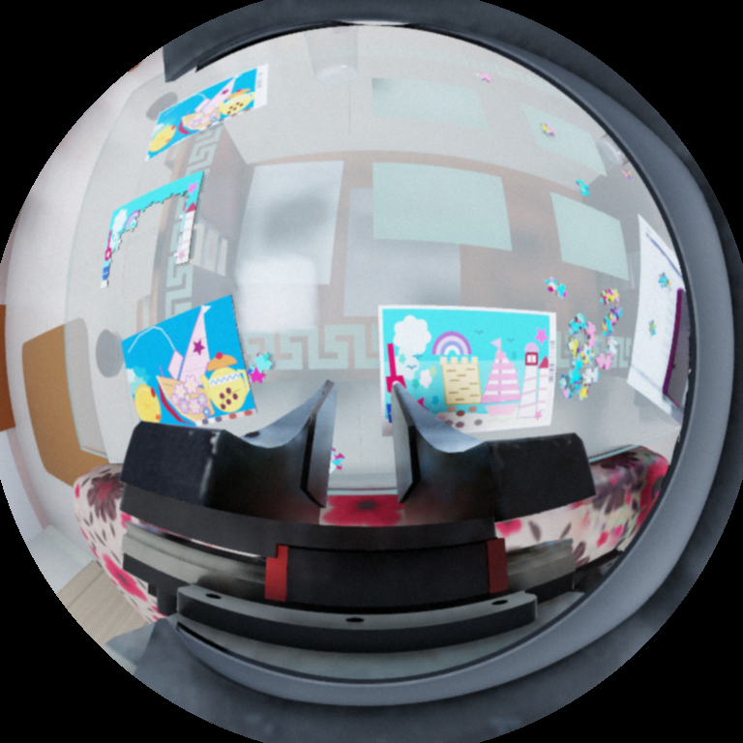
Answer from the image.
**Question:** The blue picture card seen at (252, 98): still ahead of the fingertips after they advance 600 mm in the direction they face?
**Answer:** nope

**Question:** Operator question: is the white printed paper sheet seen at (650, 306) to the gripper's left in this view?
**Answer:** nope

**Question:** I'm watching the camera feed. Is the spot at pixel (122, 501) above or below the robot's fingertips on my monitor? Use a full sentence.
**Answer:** In the picture, the spot at pixel (122, 501) is below the robot's fingertips.

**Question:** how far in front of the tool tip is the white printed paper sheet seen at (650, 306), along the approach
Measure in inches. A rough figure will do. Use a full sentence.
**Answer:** The forward offset of the white printed paper sheet seen at (650, 306) from the gripper's fingertips along the gripper's pointing direction is 4 in.

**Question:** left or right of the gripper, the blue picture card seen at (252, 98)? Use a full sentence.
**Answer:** Horizontally, the blue picture card seen at (252, 98) is offset from the gripper to the left.

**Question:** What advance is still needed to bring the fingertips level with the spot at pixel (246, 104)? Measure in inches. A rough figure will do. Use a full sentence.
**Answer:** The gripper's remaining advance to be level with the spot at pixel (246, 104) is 10 in.

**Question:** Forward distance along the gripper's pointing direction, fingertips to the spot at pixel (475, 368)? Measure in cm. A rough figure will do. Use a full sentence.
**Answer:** The gripper's remaining advance to be level with the spot at pixel (475, 368) is 4 cm.

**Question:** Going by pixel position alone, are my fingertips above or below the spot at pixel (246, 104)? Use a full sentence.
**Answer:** The fingertips appear below the spot at pixel (246, 104) in the image.

